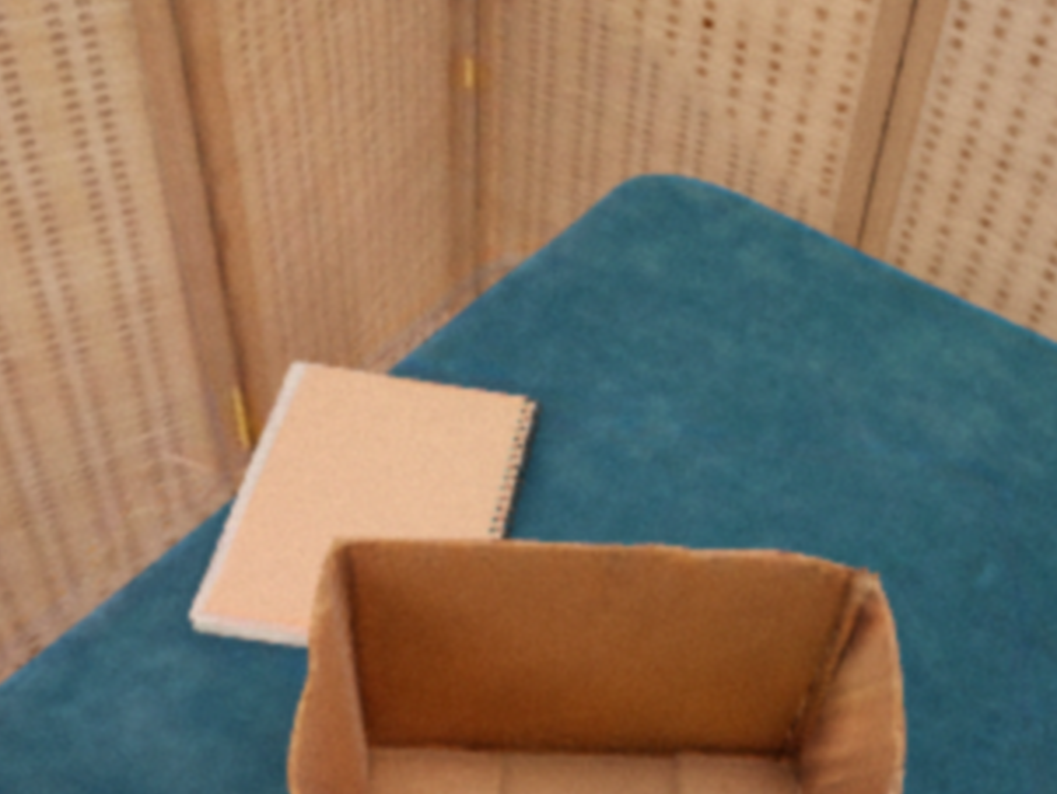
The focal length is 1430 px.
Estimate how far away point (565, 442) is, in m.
0.872
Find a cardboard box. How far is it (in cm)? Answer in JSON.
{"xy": [764, 774], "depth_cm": 71.6}
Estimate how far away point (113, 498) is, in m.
1.463
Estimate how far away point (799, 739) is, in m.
0.705
